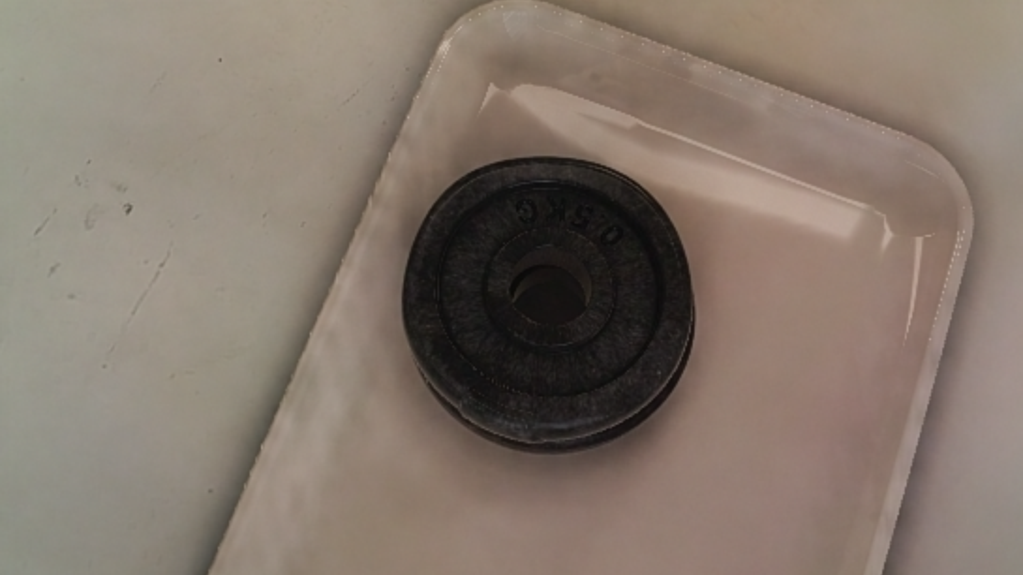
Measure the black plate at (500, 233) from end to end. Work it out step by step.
Actual size: about 9.1 cm
Opposite edges: (400, 299), (692, 299)
Apparent size = 692 - 400 = 292 px
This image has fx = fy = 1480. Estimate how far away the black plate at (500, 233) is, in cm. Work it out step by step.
Depth = focal length * actual size / apparent size = 1480 * 9.1 / 292 = 46.1 cm
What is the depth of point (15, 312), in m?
0.474
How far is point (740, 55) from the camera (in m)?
0.535
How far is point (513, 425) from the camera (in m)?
0.446
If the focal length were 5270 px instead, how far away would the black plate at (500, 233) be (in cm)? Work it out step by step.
Depth = focal length * actual size / apparent size = 5270 * 9.1 / 292 = 164.2 cm
